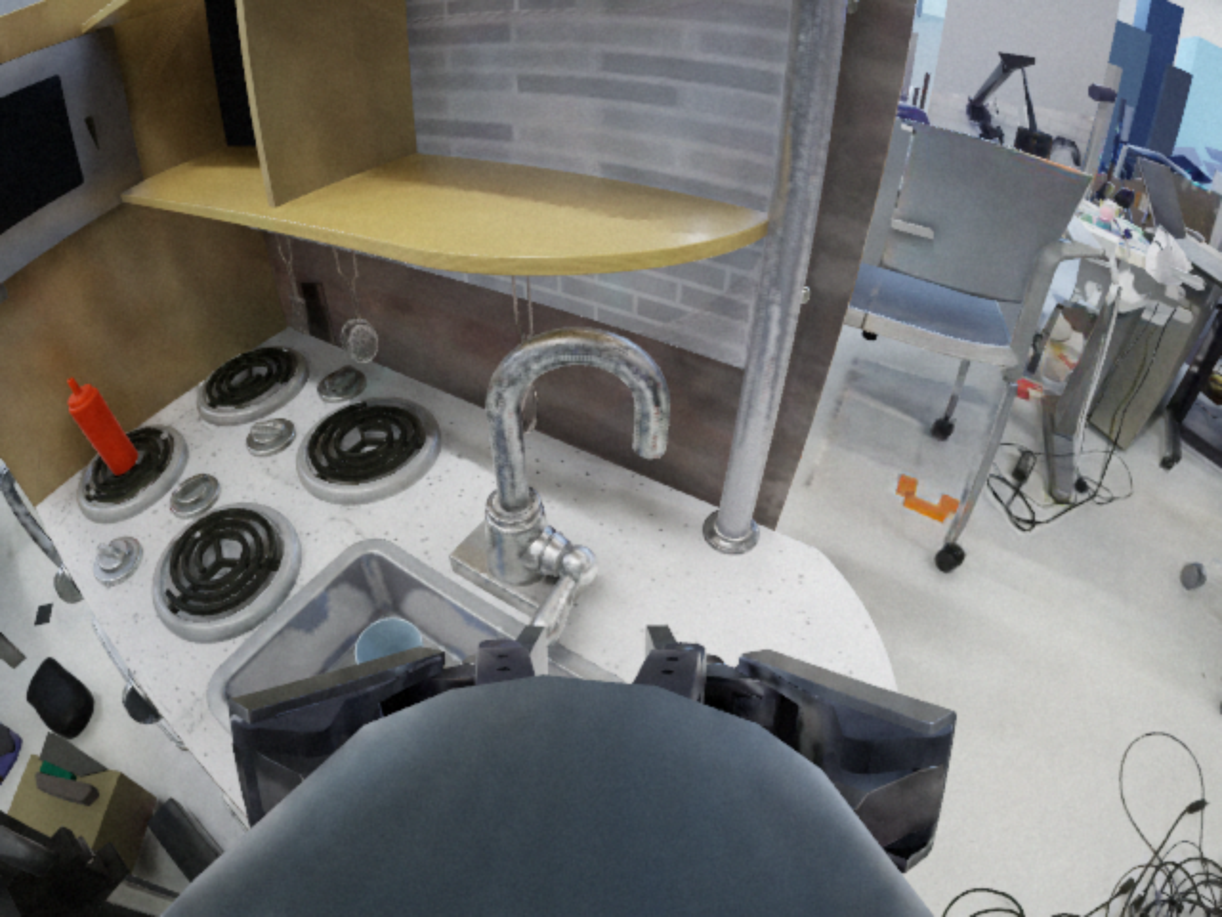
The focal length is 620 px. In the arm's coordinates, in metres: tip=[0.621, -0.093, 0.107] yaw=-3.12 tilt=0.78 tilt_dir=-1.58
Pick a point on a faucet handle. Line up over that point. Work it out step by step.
Faucet handle: at (550, 610)
Spot straight below the gripper: (594, 807)
Gap right in the image ≈ -0.028 m
Gap up in the image ≈ 0.112 m
Image right, in the arm's axes = (cos(yaw), sin(yaw)) = (cos(-3.12), sin(-3.12)) = (-1.000, -0.022)
Image up, in the arm's axes = (-sin(yaw), cos(yaw)) = (0.022, -1.000)
Move = gap right × image right + gap up × image up = -0.028 × (-1.000, -0.022) + 0.112 × (0.022, -1.000) = (0.030, -0.111) m
New position = tip + move = (0.621, -0.093) + (0.030, -0.111) = (0.651, -0.204) m
Distance to move = √(0.030² + (-0.111)²) = 0.115 m
Lined up before the move (within 0.02 m)? 0.115 ≥ 0.02, so no
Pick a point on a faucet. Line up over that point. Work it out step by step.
Faucet: at (646, 381)
Spot straight below the gripper: (594, 807)
Gap right in the image ≈ 0.022 m
Gap up in the image ≈ 0.160 m
Image right, in the arm's axes = (cos(yaw), sin(yaw)) = (cos(-3.12), sin(-3.12)) = (-1.000, -0.022)
Image up, in the arm's axes = (-sin(yaw), cos(yaw)) = (0.022, -1.000)
Move = gap right × image right + gap up × image up = 0.022 × (-1.000, -0.022) + 0.160 × (0.022, -1.000) = (-0.018, -0.160) m
New position = tip + move = (0.621, -0.093) + (-0.018, -0.160) = (0.603, -0.253) m
Distance to move = √((-0.018)² + (-0.160)²) = 0.161 m
Lined up before the move (within 0.02 m)? 0.161 ≥ 0.02, so no
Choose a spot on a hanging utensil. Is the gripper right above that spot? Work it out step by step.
Hanging utensil: at (359, 333)
Spot straight below the gripper: (594, 807)
Gap right in the image ≈ -0.215 m
Gap up in the image ≈ 0.358 m
Image right, in the arm's axes = (cos(yaw), sin(yaw)) = (cos(-3.12), sin(-3.12)) = (-1.000, -0.022)
Image up, in the arm's axes = (-sin(yaw), cos(yaw)) = (0.022, -1.000)
Move = gap right × image right + gap up × image up = -0.215 × (-1.000, -0.022) + 0.358 × (0.022, -1.000) = (0.223, -0.353) m
New position = tip + move = (0.621, -0.093) + (0.223, -0.353) = (0.844, -0.446) m
Distance to move = √(0.223² + (-0.353)²) = 0.418 m
Lined up (within 0.02 m)? 0.418 ≥ 0.02, so no
